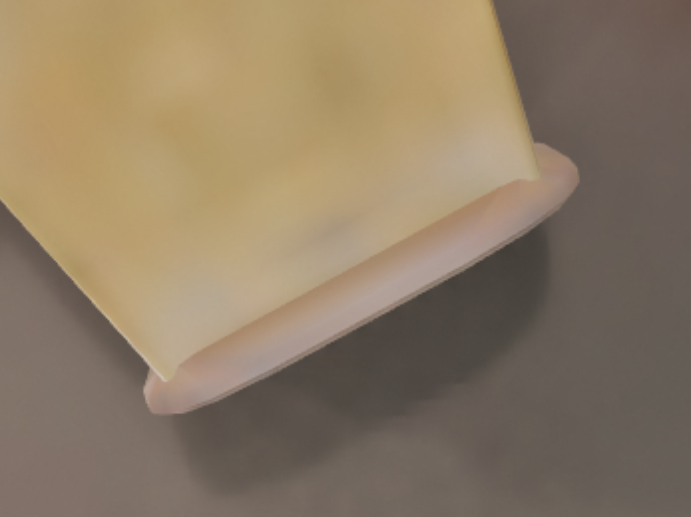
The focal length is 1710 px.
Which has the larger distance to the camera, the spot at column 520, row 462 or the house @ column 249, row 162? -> the spot at column 520, row 462
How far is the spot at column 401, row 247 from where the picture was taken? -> about 171 millimetres
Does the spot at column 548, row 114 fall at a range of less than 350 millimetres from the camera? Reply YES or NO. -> YES
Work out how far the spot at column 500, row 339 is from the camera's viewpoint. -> about 219 millimetres
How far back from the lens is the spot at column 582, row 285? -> about 219 millimetres
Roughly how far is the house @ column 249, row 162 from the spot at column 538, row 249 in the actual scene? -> about 59 millimetres
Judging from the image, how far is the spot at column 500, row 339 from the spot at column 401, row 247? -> about 51 millimetres
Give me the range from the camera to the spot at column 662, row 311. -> about 220 millimetres
